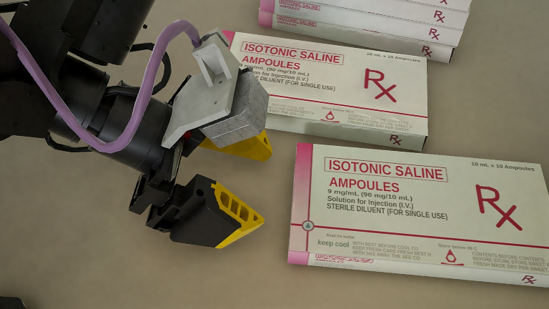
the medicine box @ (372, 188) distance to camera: 478 millimeters
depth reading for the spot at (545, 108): 580 millimeters
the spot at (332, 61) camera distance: 579 millimeters
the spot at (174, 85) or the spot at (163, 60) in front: the spot at (163, 60)
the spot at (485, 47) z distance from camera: 638 millimeters
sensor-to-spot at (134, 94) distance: 396 millimeters
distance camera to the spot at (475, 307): 439 millimeters
